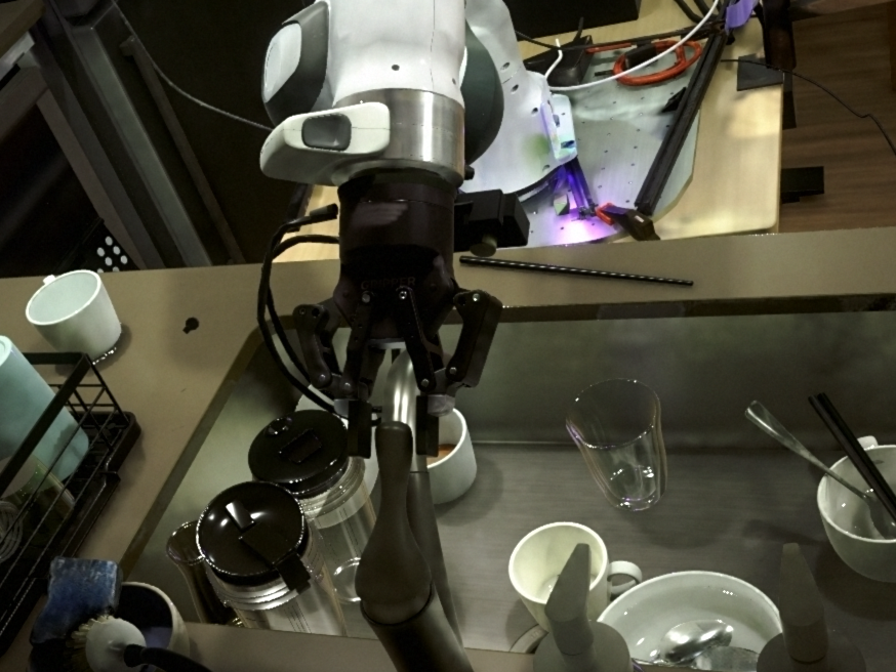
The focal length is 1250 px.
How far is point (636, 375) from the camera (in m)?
1.230
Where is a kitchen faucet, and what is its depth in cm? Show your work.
Location: (395, 549)
Opposite edges: (387, 623), (412, 435)
Size in the image = √((412 − 387)² + (623 − 435)²) = 190 px
True size ≈ 11.9 cm
Depth = focal length × true size ÷ size in the image = 1250 × 11.9 ÷ 190 = 78.3 cm
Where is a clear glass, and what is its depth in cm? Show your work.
Location: (621, 468)
Opposite edges: (608, 380), (624, 510)
Size in the image = √((624 − 608)² + (510 − 380)²) = 131 px
True size ≈ 13.0 cm
Depth = focal length × true size ÷ size in the image = 1250 × 13.0 ÷ 131 = 124.0 cm
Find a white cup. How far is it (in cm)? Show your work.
Location: (57, 311)
Opposite edges: (41, 335), (110, 300)
Size in the image = √((110 − 41)² + (335 − 300)²) = 77 px
True size ≈ 8.3 cm
Depth = focal length × true size ÷ size in the image = 1250 × 8.3 ÷ 77 = 134.7 cm
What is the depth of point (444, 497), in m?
1.298
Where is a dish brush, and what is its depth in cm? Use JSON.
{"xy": [128, 658], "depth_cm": 95.6}
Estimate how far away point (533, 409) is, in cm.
130.8
